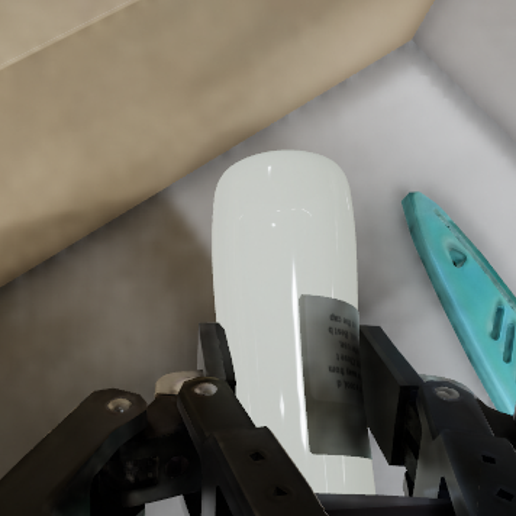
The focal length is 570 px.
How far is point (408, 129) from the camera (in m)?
0.226
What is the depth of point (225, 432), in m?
0.099
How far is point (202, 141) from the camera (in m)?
0.198
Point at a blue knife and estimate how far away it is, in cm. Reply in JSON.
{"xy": [508, 367], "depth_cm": 18.4}
